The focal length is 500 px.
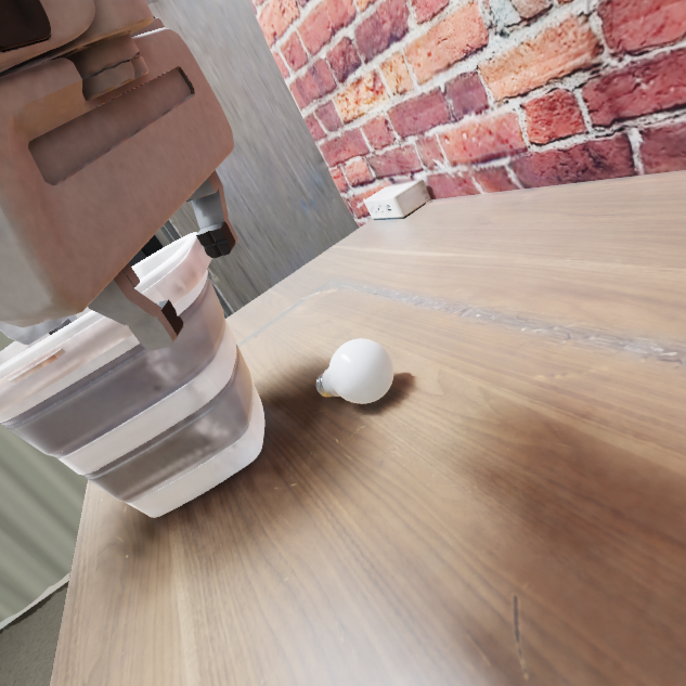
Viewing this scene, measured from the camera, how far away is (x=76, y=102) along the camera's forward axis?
7.52 inches

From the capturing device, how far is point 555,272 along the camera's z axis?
0.491 m

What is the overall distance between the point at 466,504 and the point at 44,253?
10.23 inches

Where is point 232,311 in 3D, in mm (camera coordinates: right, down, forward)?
(-484, -138, 2184)

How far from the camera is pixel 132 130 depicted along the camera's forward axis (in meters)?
0.230

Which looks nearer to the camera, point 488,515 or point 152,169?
point 152,169

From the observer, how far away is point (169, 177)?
0.805 ft

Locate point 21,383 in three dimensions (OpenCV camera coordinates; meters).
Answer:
(-0.228, 0.028, 0.354)

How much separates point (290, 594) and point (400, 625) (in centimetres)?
8.6

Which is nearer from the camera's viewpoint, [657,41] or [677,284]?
[677,284]

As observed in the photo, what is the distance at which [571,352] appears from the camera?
0.377 m

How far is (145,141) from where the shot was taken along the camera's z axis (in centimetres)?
23.3

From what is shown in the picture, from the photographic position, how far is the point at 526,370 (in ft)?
1.270

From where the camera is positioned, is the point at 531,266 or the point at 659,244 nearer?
the point at 659,244

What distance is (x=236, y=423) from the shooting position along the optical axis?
0.459 meters

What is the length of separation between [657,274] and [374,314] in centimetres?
31.8

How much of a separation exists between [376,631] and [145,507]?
29.3cm
